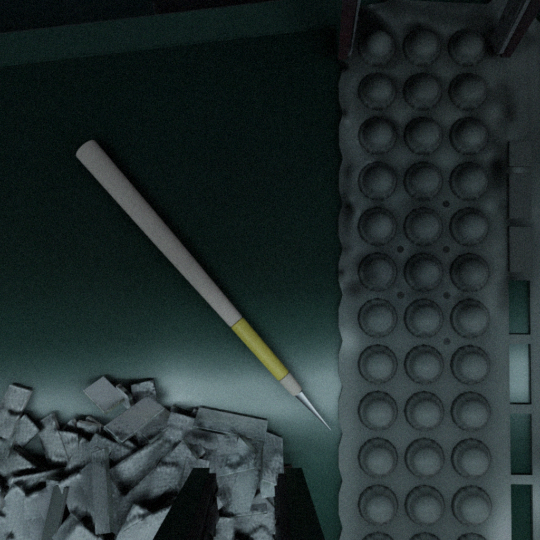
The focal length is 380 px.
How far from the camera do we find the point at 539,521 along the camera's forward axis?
192 mm

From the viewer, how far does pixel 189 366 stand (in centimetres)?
19.7

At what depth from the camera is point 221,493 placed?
0.183 m

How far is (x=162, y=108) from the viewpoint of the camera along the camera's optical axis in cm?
20.1

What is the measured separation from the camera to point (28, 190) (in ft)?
0.657

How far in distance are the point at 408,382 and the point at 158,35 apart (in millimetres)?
223

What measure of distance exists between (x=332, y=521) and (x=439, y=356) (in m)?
0.099

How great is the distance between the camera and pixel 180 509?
0.277ft

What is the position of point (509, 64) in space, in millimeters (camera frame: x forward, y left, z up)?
(198, -124, 106)

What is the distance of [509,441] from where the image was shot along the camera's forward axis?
0.193m

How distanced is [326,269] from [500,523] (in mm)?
153

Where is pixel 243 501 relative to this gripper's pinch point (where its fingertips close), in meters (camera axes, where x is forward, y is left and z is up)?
(0.083, 0.007, -0.051)

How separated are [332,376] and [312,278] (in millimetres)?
51

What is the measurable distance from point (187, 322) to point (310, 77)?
0.143m

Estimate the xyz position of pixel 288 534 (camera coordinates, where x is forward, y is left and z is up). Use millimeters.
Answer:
(76, -4, -53)

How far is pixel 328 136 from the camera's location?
20.0cm

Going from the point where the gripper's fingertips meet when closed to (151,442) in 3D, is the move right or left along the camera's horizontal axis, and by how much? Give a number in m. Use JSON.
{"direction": "left", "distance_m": 0.049}

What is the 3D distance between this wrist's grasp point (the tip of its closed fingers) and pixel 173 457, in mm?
93

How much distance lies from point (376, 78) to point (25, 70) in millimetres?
183

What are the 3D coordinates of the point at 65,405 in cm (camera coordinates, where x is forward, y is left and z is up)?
(19.7, 10.5, -7.0)

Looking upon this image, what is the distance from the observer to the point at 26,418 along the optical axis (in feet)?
0.629

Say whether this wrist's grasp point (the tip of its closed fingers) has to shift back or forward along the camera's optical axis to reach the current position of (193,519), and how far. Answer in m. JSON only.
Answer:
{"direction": "back", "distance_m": 0.020}
